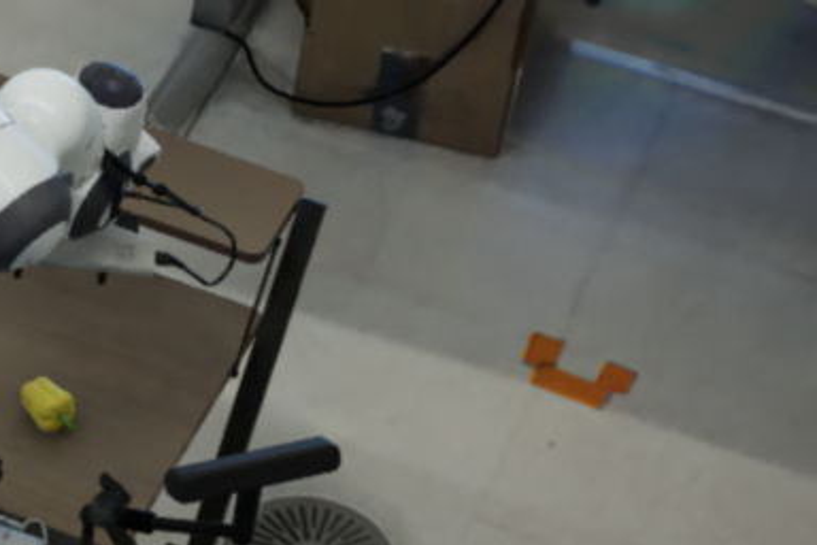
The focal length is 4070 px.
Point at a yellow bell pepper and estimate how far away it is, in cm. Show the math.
Position in the image: (49, 399)
Edges: (47, 378), (47, 432)
Apparent size = 432 - 378 = 54 px
Actual size ≈ 6.1 cm
Depth = focal length * actual size / apparent size = 4070 * 6.1 / 54 = 459.8 cm
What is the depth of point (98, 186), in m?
4.108
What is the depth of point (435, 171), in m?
6.004
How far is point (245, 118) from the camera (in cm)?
604.1
